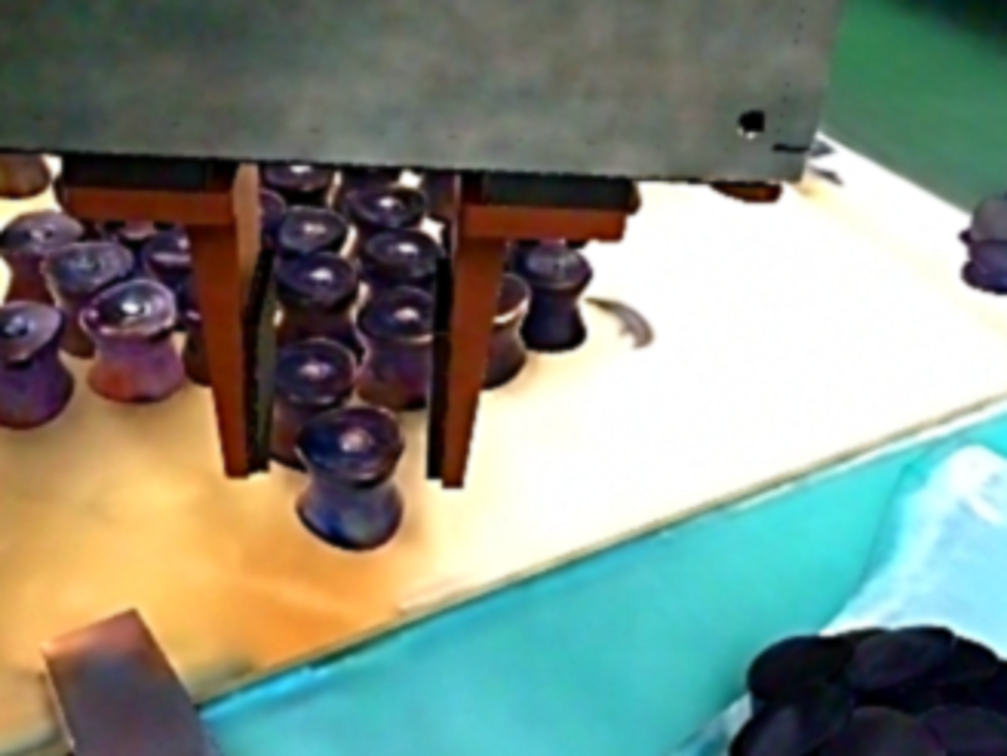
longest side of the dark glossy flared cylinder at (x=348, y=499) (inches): 1.2
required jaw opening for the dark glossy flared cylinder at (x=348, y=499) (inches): 0.7
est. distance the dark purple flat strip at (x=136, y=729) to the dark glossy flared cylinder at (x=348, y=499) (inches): 2.4
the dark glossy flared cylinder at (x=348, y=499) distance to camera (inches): 10.4
